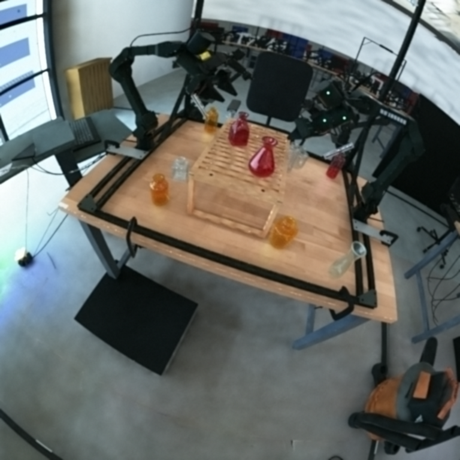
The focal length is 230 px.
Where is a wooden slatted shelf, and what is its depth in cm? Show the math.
Location: (196, 168)
Edges: (196, 161), (284, 189)
Apparent size = √((284 - 196)² + (189 - 161)²) = 92 px
Actual size ≈ 25.0 cm
Distance = focal length × actual size / apparent size = 230 × 25.0 / 92 = 62.5 cm
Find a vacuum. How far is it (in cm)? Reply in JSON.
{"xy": [407, 405], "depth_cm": 59.0}
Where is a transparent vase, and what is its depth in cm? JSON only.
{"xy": [344, 266], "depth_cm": 57.3}
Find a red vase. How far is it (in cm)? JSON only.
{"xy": [335, 168], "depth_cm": 92.1}
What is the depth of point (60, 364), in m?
0.85
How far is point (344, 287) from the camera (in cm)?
56.8
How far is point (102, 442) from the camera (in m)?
0.65
